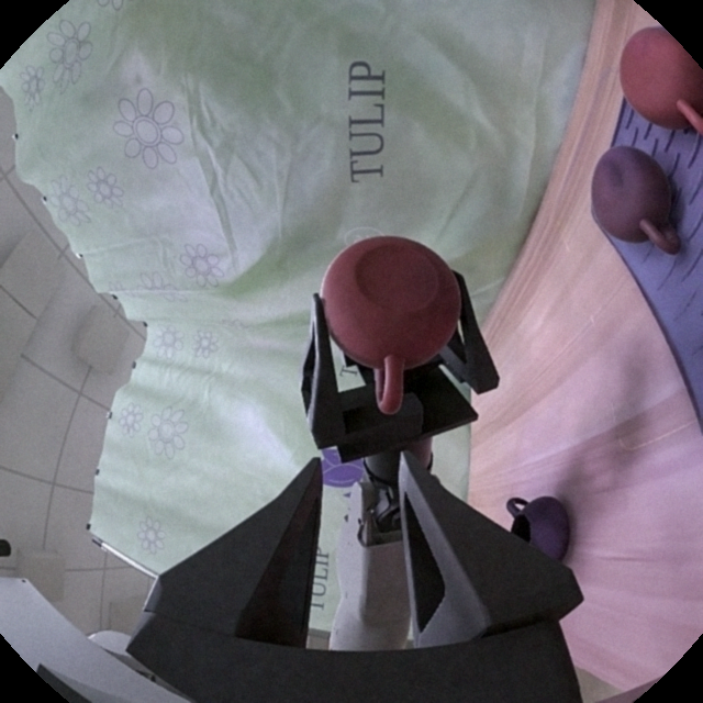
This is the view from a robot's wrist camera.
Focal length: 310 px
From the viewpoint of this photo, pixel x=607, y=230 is 0.17 m away.
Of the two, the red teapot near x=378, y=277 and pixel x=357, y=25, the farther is pixel x=357, y=25.
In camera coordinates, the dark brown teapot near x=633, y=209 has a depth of 0.14 m.
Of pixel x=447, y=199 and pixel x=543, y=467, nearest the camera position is pixel x=543, y=467.
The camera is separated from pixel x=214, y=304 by 0.75 m.
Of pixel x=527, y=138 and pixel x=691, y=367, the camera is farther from pixel x=527, y=138.
